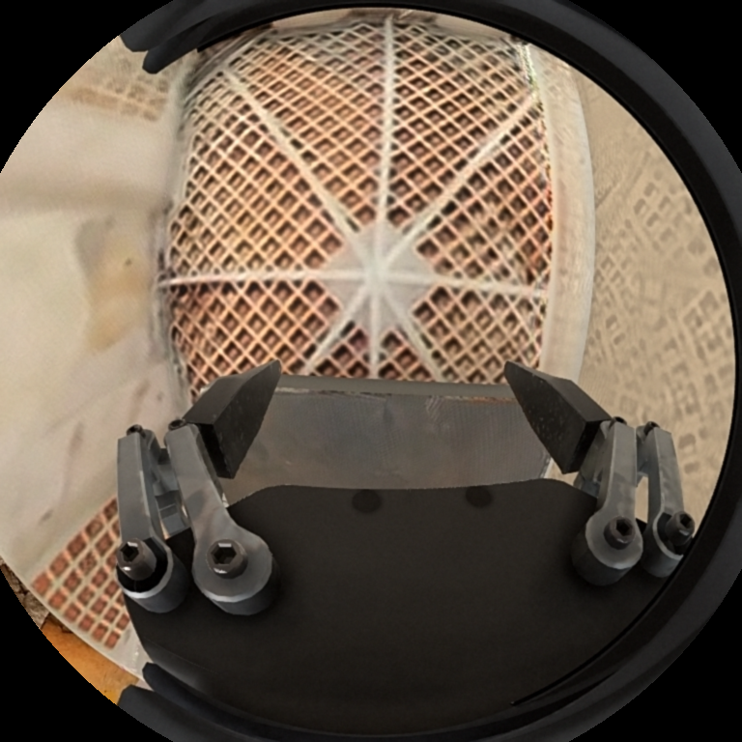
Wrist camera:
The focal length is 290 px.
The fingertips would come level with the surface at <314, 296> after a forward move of 38 millimeters.
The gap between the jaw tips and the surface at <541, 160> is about 162 millimeters.
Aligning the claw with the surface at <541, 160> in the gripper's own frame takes 98 millimeters right and 118 millimeters up.
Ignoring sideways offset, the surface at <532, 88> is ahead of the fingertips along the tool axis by 59 millimeters.
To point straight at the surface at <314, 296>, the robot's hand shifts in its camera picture up.
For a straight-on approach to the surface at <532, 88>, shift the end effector 102 millimeters right and 183 millimeters up.
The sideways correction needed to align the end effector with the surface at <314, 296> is 43 millimeters left.
